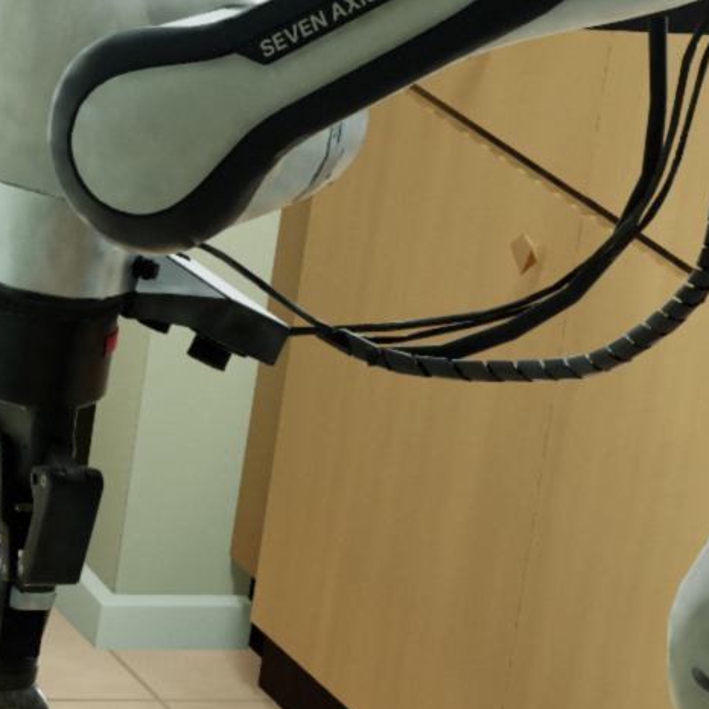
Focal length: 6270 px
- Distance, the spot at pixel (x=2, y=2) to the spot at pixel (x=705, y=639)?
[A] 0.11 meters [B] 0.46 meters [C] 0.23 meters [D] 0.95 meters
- B
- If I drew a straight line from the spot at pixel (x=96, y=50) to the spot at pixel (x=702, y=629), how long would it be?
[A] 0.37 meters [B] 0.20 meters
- A
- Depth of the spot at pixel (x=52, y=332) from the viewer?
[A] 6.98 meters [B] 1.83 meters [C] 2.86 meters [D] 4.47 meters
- C
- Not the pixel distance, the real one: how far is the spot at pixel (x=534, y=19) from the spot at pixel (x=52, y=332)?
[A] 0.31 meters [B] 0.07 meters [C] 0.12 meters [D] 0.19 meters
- A
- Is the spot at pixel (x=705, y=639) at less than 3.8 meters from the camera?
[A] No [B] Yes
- B
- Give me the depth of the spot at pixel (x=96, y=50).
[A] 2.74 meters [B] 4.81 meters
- A
